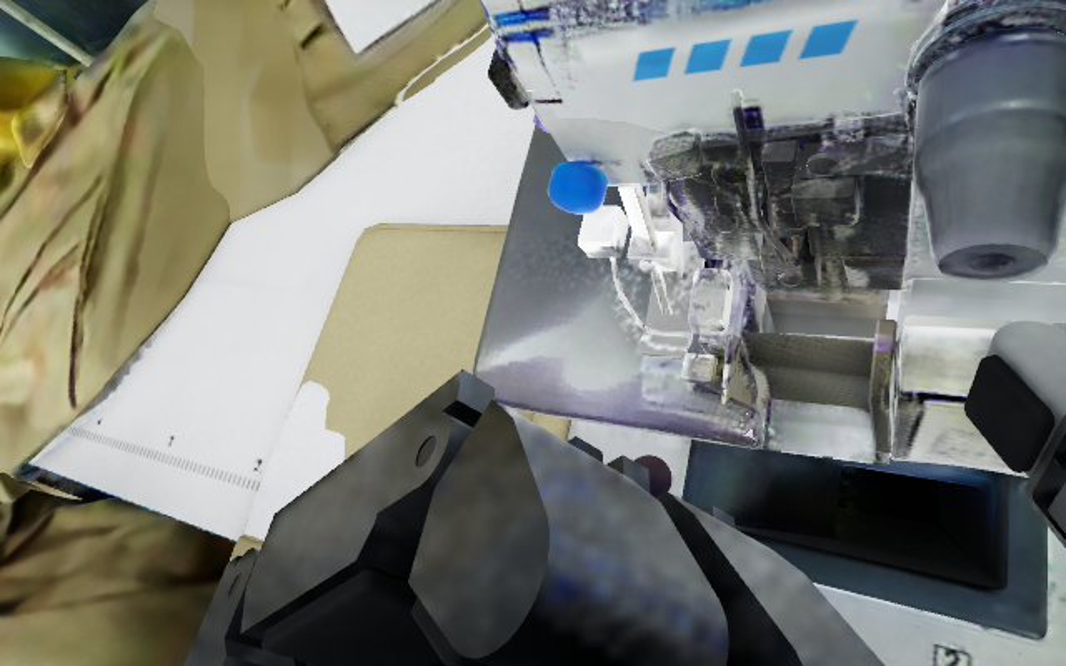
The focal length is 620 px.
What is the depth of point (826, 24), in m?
0.113
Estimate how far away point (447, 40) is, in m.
0.493
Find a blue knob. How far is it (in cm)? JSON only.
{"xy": [570, 185], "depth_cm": 16.6}
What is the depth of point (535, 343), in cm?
24.3
